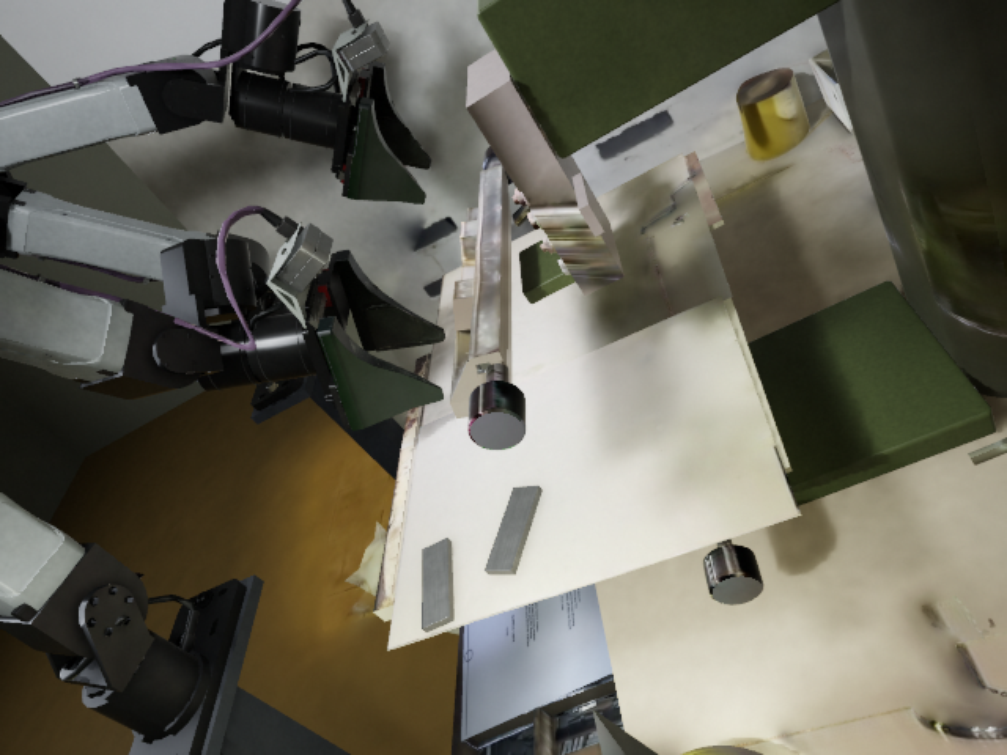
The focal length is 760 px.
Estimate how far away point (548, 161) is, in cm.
46.7
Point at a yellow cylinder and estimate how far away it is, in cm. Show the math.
Location: (760, 99)
Edges: (759, 74), (783, 154)
Span in the image = √((783 − 759)² + (154 − 74)²) = 84 px
Actual span ≈ 10.0 cm
Depth = focal length × actual span ÷ span in the image = 760 × 10.0 ÷ 84 = 90.5 cm
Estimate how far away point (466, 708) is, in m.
0.912
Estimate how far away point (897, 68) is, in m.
0.407
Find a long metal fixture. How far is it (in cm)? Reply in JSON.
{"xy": [499, 420], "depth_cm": 40.8}
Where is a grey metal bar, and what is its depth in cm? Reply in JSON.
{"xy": [436, 560], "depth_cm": 56.2}
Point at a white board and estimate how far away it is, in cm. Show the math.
Location: (633, 434)
Edges: (406, 523), (761, 405)
Span in the image = √((761 − 406)² + (523 − 405)²) = 374 px
Actual span ≈ 29.1 cm
Depth = focal length × actual span ÷ span in the image = 760 × 29.1 ÷ 374 = 59.1 cm
